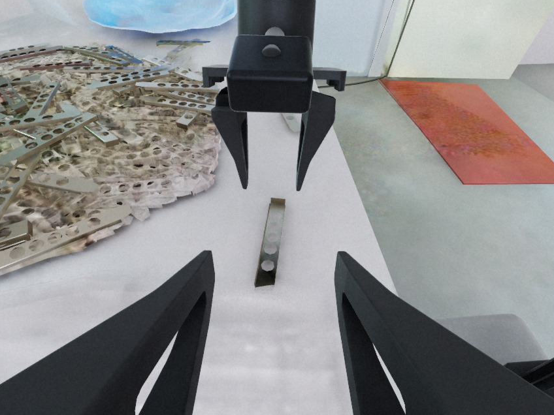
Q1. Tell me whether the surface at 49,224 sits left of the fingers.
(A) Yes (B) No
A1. A

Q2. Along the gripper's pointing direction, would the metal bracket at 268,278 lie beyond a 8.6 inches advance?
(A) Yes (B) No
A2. B

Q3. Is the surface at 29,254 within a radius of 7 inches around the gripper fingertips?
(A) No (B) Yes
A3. A

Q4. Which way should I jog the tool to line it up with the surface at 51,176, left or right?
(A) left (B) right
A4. A

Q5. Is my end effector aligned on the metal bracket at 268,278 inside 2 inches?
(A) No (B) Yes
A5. A

